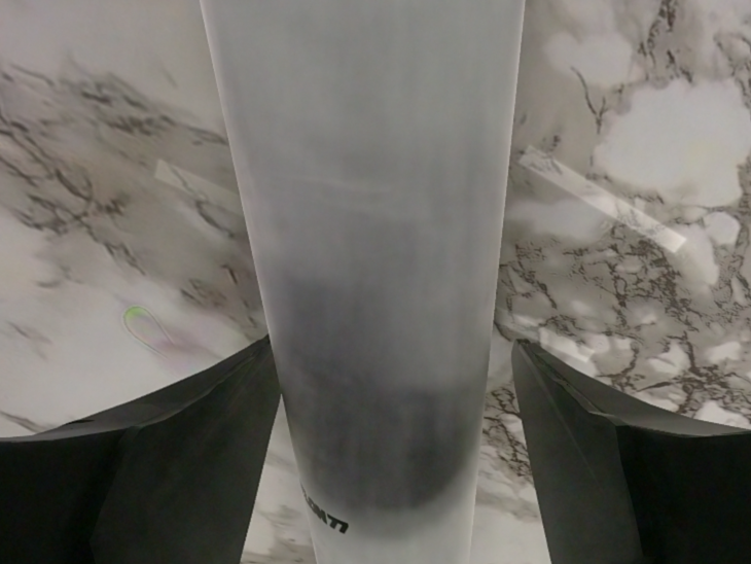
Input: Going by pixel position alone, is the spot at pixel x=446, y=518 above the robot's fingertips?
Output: No.
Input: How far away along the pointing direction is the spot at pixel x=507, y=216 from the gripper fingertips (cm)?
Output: Roughly 3.5 cm.
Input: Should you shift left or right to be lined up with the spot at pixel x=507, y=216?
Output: right
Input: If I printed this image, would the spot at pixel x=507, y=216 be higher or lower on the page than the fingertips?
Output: Higher.
